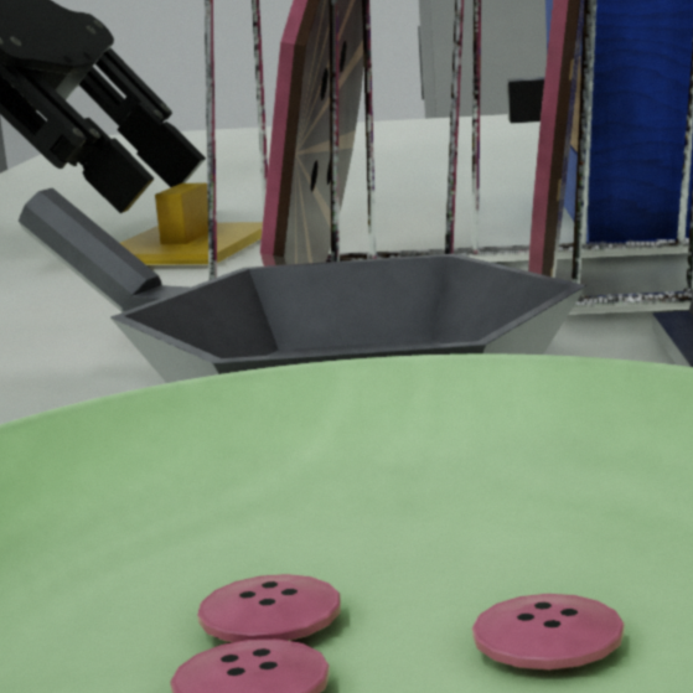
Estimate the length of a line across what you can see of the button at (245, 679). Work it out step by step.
Actual size ~ 2.3 cm
Edge pixels: (171, 679), (328, 679)
Size in the image = 328 - 171 = 157 px
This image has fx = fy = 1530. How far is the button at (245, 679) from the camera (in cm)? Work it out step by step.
Depth = focal length * actual size / size in the image = 1530 * 2.3 / 157 = 22.4 cm
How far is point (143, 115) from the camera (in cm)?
59.8
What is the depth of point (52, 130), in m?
0.54
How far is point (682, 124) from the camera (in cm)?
53.0
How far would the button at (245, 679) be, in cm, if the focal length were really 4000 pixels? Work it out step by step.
Depth = focal length * actual size / size in the image = 4000 * 2.3 / 157 = 58.6 cm
